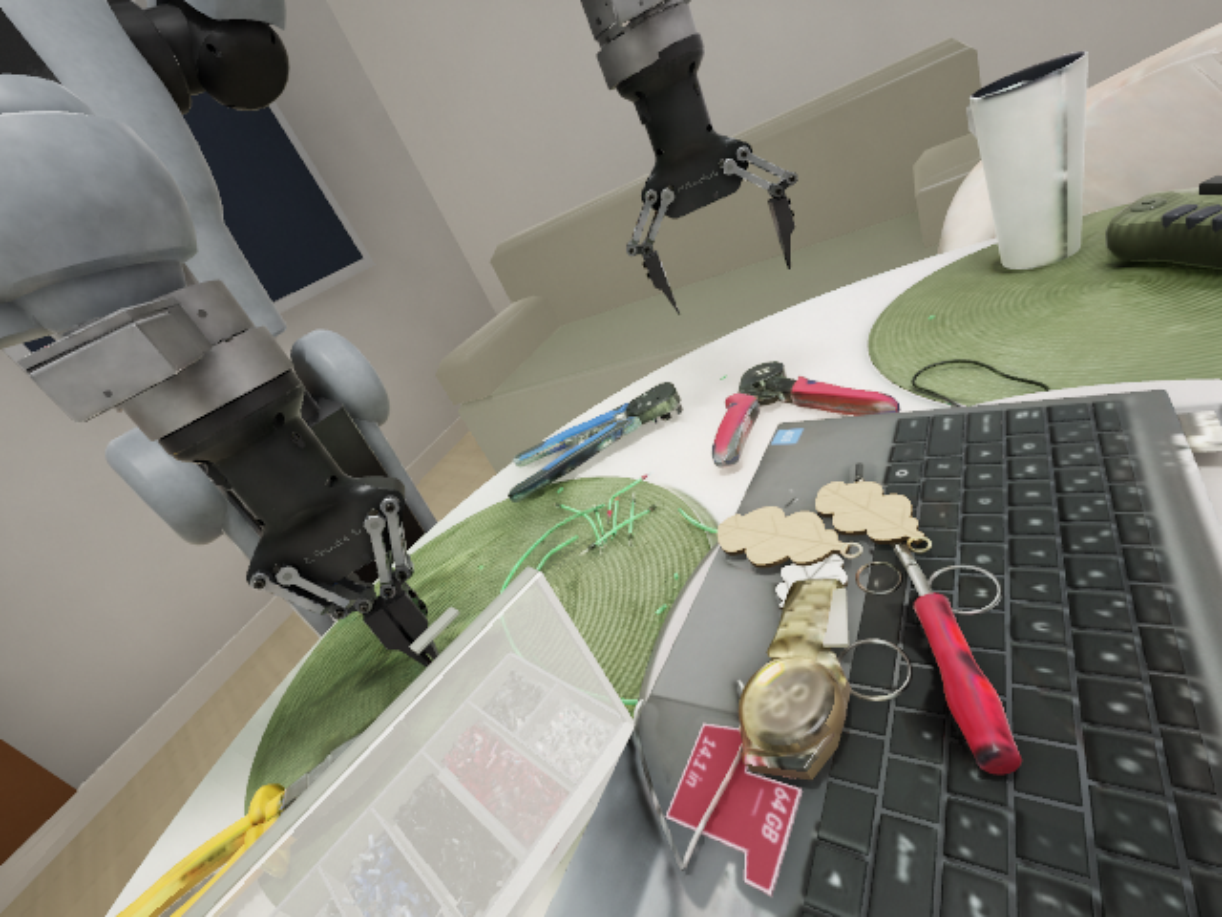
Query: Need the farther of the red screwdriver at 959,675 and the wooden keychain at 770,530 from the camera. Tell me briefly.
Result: The wooden keychain, I'd say.
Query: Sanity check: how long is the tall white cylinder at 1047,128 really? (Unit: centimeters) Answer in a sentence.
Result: I'd guess 17.7 cm.
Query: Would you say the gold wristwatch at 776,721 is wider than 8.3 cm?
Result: nope
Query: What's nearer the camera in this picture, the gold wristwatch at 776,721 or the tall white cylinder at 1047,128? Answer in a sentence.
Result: The gold wristwatch sits closer.
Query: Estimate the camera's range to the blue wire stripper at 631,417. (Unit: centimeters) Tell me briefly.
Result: About 59.6 cm.
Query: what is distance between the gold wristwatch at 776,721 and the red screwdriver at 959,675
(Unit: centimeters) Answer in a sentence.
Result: I'd say 6.7 cm.
